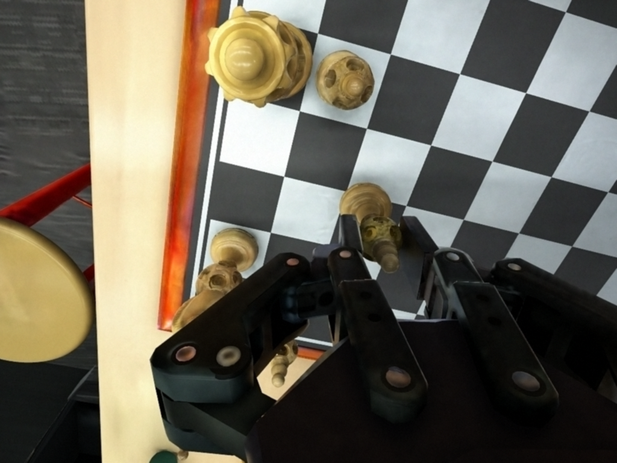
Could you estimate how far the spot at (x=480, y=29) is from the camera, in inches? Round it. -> ~7in.
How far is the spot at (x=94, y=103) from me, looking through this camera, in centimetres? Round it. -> ~22cm.
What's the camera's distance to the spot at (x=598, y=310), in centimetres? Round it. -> ~10cm.
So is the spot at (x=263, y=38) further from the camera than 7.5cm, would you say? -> Yes.
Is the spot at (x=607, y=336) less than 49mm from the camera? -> No.
